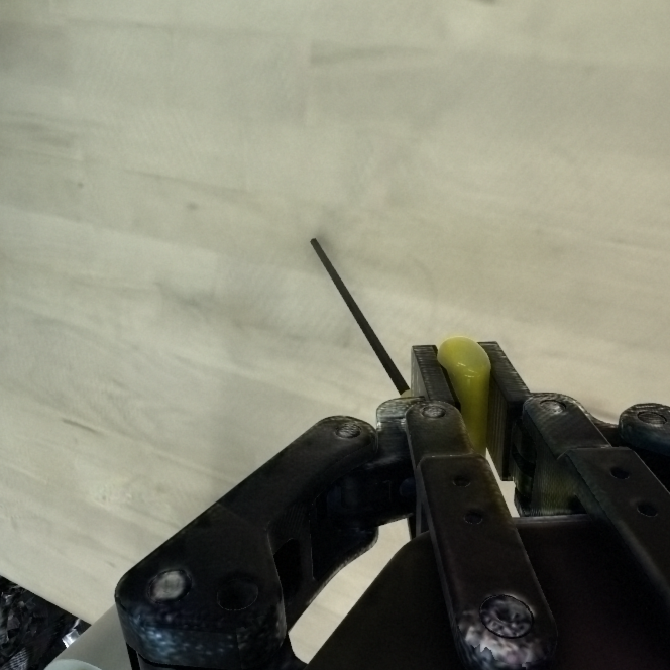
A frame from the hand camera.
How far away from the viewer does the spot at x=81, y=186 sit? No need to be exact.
Around 0.42 m
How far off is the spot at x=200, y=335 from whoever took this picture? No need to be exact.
Around 0.41 m
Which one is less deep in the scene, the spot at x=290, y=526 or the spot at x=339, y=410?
The spot at x=290, y=526
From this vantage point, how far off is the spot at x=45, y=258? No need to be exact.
Around 0.46 m
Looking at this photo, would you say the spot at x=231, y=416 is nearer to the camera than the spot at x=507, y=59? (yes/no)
No
